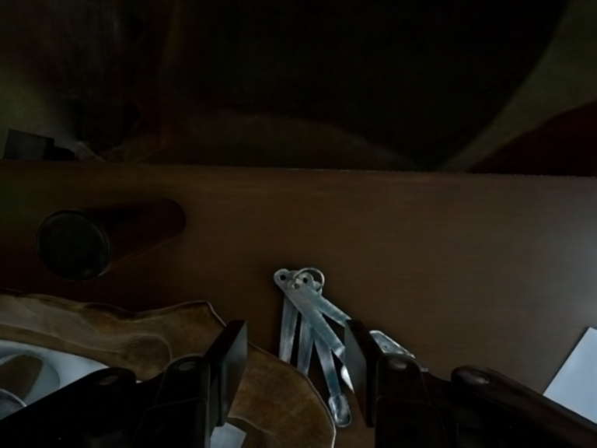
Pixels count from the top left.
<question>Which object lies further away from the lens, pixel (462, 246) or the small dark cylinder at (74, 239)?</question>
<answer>pixel (462, 246)</answer>
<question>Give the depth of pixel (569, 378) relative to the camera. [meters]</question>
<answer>0.208 m</answer>
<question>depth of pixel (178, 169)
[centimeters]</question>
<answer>18.1 cm</answer>
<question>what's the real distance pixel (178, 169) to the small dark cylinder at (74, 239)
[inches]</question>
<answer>3.3 in</answer>
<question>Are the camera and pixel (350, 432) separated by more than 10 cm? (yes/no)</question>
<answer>yes</answer>
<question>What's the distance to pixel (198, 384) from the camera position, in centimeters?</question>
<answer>6.4 cm</answer>
